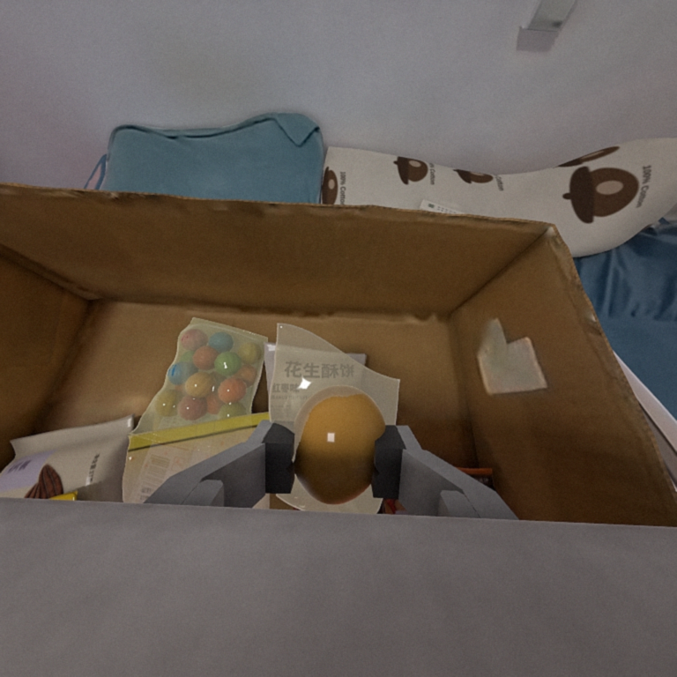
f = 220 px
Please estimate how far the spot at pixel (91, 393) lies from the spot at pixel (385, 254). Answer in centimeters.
roughly 25 centimeters
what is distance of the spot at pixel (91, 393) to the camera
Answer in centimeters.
roughly 17 centimeters
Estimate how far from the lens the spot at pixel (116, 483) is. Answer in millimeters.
roughly 140 millimeters
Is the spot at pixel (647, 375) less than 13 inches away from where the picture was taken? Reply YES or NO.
NO
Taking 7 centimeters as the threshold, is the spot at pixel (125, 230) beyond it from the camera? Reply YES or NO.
YES
